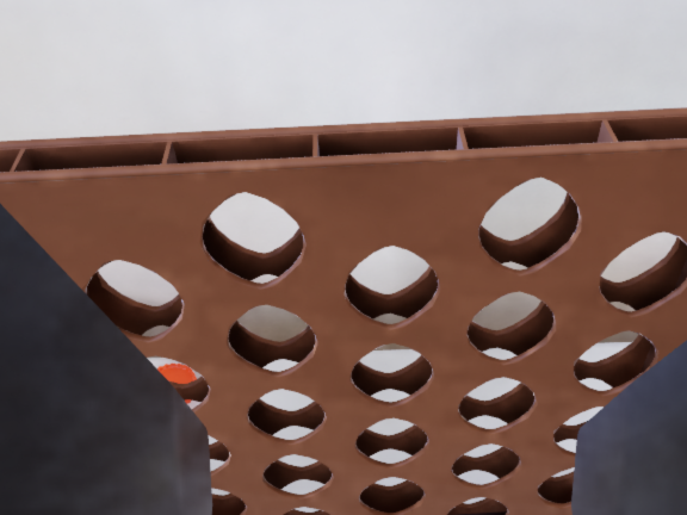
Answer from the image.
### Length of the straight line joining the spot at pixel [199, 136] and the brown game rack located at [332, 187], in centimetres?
Approx. 3.3 cm.

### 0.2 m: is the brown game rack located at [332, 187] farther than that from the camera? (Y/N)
N.

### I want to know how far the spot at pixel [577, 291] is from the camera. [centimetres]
Approx. 18.4 cm.

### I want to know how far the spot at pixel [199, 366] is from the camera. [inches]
Approx. 8.0 in.

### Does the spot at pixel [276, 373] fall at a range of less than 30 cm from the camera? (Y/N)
Y.

